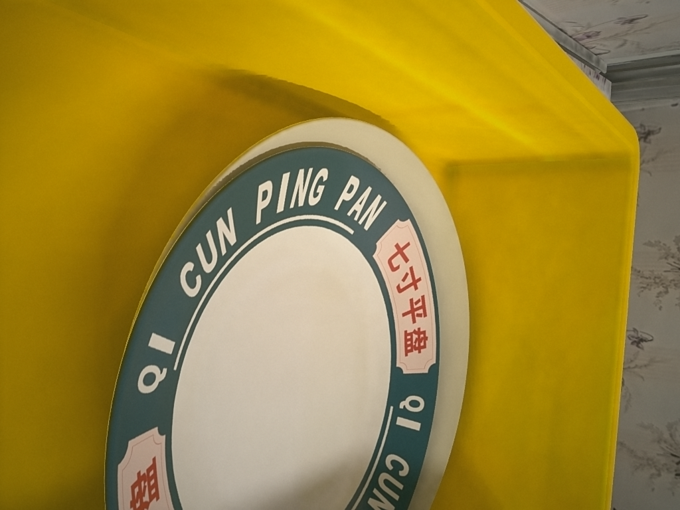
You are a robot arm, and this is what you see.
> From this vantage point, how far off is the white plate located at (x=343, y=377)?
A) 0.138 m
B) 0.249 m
B
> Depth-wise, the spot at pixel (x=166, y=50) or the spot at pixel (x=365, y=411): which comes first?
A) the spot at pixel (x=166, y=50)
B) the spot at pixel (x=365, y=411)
A
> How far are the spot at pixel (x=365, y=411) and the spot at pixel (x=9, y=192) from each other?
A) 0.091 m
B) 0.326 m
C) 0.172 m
C
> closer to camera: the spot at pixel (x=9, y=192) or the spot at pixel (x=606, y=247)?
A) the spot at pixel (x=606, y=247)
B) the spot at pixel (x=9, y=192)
B
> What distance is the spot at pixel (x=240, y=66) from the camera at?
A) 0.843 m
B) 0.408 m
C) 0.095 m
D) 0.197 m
D
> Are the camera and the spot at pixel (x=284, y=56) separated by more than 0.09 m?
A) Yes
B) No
A
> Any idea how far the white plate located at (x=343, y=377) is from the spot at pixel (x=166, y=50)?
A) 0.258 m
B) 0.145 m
B
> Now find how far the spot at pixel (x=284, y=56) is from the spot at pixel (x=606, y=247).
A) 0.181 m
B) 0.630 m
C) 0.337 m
A
